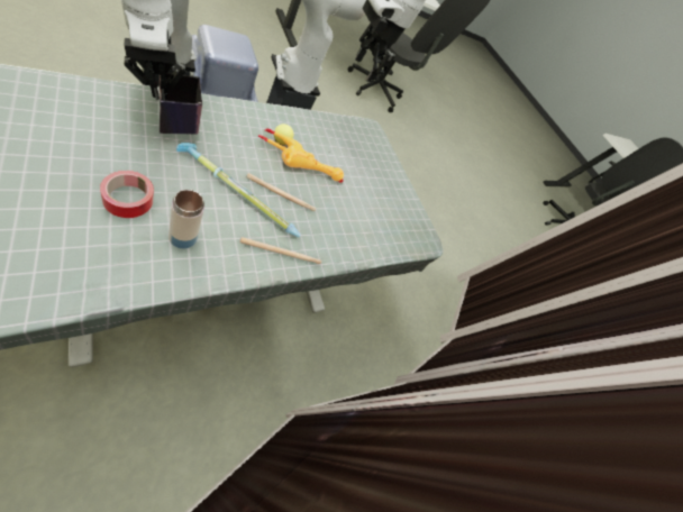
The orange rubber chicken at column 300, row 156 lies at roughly 94.7cm from the camera.
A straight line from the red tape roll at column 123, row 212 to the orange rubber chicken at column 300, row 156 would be 52.1cm long.
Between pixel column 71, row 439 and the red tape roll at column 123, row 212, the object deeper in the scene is pixel column 71, row 439.
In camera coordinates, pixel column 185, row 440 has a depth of 113.8cm.
